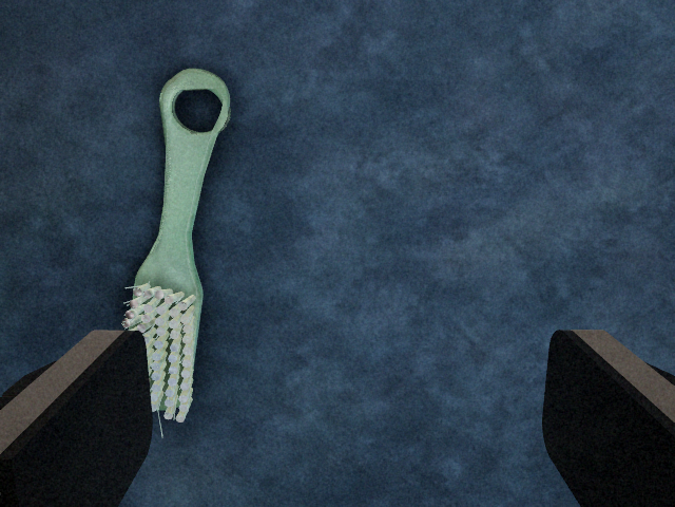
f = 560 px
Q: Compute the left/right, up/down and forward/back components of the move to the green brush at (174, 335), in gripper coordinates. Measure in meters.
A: Left by 0.073 m, then down by 0.051 m, then forward by 0.146 m
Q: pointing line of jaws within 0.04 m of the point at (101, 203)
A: No
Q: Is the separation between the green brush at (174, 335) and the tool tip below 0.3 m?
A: Yes
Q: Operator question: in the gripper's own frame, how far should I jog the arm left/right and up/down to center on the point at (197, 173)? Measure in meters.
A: Left by 0.063 m, then up by 0.018 m
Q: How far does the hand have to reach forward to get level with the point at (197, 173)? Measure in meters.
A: 0.161 m
